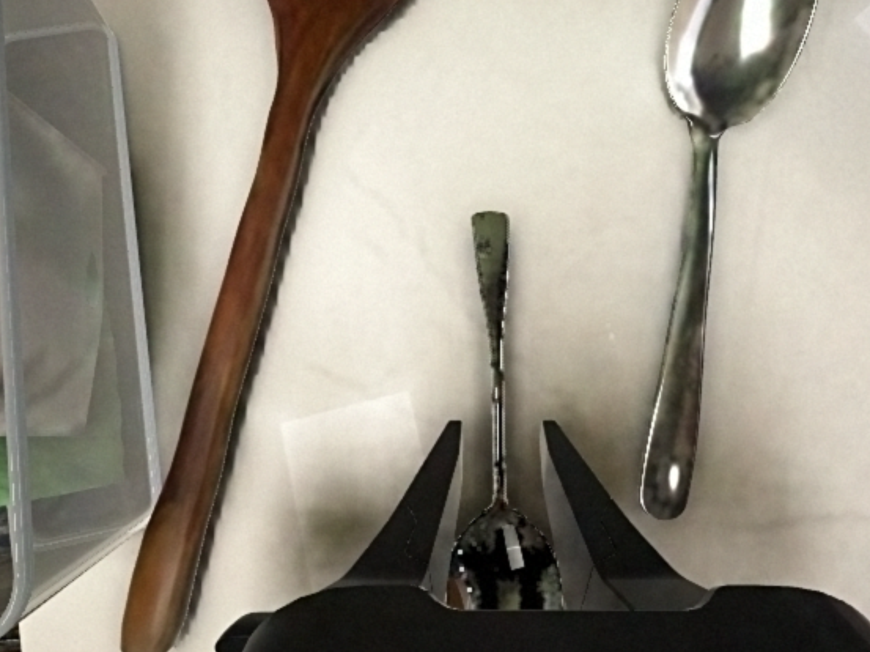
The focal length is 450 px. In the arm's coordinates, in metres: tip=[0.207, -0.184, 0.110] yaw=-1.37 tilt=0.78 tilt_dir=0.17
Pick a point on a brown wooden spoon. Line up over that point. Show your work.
Brown wooden spoon: pixel (320, 7)
Where the gripper would land: (497, 428)
Error right in the image ≈ -0.075 m
Error up in the image ≈ 0.177 m
Image right, in the arm's axes = (cos(yaw), sin(yaw)) = (cos(-1.37), sin(-1.37)) = (0.199, -0.980)
Image up, in the arm's axes = (-sin(yaw), cos(yaw)) = (0.980, 0.199)
Move = error right * image right + error up * image up = -0.075 * (0.199, -0.980) + 0.177 * (0.980, 0.199) = (0.159, 0.109) m
New position = tip + move = (0.207, -0.184) + (0.159, 0.109) = (0.366, -0.075) m
Distance to move = sqrt(0.159^2 + 0.109^2) = 0.193 m
Lined up already (within 0.02 m)? 0.193 >= 0.02, so no
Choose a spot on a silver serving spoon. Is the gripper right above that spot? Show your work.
Silver serving spoon: pixel (746, 48)
Where the gripper would land: (497, 428)
Error right in the image ≈ 0.105 m
Error up in the image ≈ 0.157 m
Image right, in the arm's axes = (cos(yaw), sin(yaw)) = (cos(-1.37), sin(-1.37)) = (0.199, -0.980)
Image up, in the arm's axes = (-sin(yaw), cos(yaw)) = (0.980, 0.199)
Move = error right * image right + error up * image up = 0.105 * (0.199, -0.980) + 0.157 * (0.980, 0.199) = (0.175, -0.072) m
New position = tip + move = (0.207, -0.184) + (0.175, -0.072) = (0.382, -0.256) m
Distance to move = sqrt(0.175^2 + (-0.072)^2) = 0.189 m
Lined up (within 0.02 m)? 0.189 >= 0.02, so no
